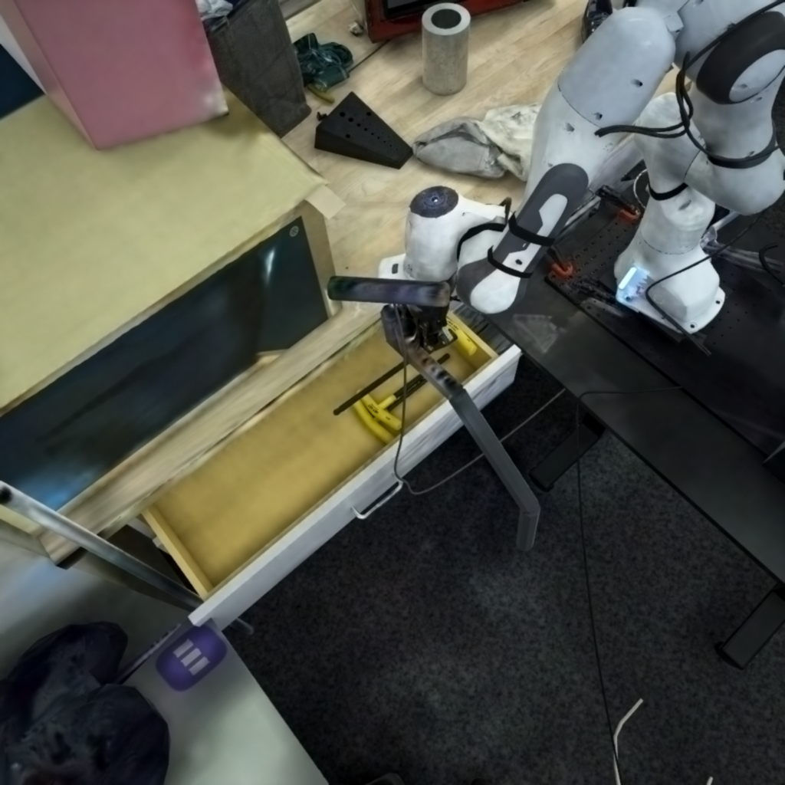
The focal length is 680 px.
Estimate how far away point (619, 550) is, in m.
1.928
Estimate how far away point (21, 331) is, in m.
0.926
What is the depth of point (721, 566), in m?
1.892
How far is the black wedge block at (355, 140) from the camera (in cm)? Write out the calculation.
True size: about 15.9 cm
Endpoints: (328, 115), (382, 165)
Apparent size = sqrt((382 - 328)^2 + (165 - 115)^2) = 74 px
Distance from the camera = focal length * true size / apparent size = 680 * 15.9 / 74 = 146.1 cm
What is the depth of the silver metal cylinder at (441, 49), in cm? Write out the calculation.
True size: about 9.8 cm
Endpoints: (422, 49), (468, 49)
Apparent size = 468 - 422 = 46 px
Distance from the camera = focal length * true size / apparent size = 680 * 9.8 / 46 = 144.9 cm
